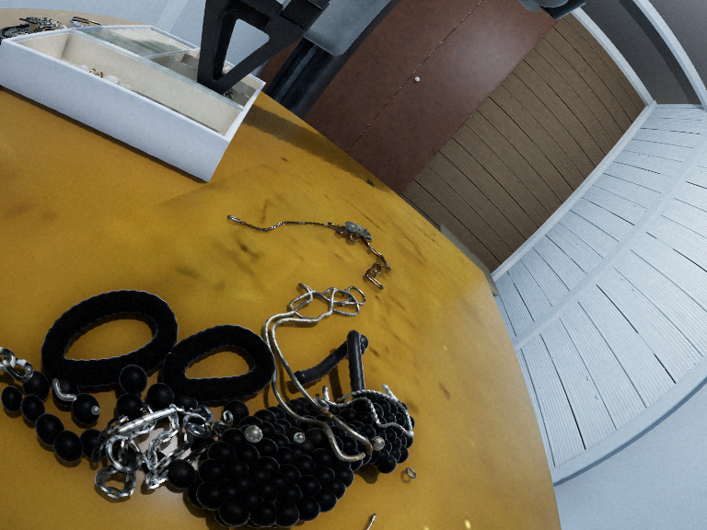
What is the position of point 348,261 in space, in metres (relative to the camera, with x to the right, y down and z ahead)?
(-0.003, -0.002, 0.171)

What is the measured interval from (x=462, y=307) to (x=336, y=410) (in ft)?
0.61

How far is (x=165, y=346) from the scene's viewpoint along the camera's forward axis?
64 millimetres

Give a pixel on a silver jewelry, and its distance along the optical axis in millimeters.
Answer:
(306, 318), 111 millimeters

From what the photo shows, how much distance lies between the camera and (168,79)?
0.468 ft

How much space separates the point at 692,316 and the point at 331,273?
1516 millimetres

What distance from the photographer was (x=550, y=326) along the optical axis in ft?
4.96

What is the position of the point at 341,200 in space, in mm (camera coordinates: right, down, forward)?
(-9, -51, 236)

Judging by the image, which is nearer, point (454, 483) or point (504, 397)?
point (454, 483)

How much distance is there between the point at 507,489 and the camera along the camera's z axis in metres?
0.11

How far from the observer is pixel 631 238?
1.21m

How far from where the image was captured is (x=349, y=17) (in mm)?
453

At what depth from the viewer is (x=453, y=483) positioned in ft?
0.32

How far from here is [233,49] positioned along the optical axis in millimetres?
1459

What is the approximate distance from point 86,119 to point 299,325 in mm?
141

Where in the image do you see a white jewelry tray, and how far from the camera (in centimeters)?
[173,136], 11.4 centimeters

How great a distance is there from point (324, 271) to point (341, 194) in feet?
0.38

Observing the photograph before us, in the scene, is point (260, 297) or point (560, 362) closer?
point (260, 297)

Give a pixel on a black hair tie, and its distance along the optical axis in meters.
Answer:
(115, 300), 0.061 meters

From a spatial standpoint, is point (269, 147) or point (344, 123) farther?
point (344, 123)
